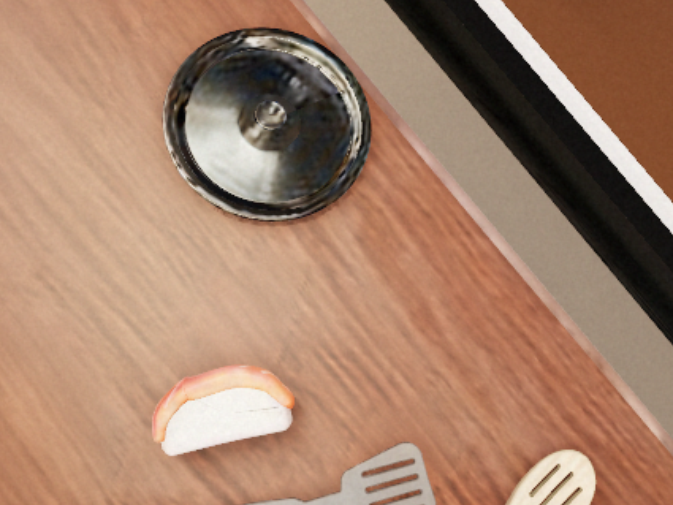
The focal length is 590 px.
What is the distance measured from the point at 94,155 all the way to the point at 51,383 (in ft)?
0.34

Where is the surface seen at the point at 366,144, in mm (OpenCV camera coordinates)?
(15, -52, 288)

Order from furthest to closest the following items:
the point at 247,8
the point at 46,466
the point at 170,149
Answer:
the point at 247,8 → the point at 170,149 → the point at 46,466

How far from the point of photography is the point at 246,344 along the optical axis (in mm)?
265

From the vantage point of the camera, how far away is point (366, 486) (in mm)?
254

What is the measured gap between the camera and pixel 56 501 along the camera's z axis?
243 mm

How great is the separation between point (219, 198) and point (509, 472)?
18.6 centimetres

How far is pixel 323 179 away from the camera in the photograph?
11.24 inches

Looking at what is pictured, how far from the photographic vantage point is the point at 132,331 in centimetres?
26.1

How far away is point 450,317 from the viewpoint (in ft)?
0.92

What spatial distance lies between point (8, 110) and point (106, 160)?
0.05 meters

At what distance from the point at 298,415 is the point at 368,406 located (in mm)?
32

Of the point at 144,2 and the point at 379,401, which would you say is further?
the point at 144,2

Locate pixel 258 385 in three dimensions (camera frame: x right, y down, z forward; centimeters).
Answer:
(-3.1, 5.3, 23.4)

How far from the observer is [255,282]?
27.2cm

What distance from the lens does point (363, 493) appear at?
0.832ft

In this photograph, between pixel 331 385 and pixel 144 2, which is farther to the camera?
pixel 144 2

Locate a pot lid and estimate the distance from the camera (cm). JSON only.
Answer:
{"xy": [241, 108], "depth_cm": 28.6}
